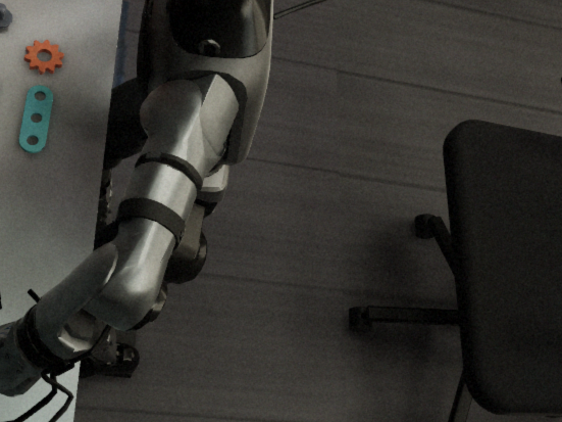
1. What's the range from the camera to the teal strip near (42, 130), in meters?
1.18
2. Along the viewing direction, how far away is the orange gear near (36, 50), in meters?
1.22
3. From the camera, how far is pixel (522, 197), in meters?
1.70
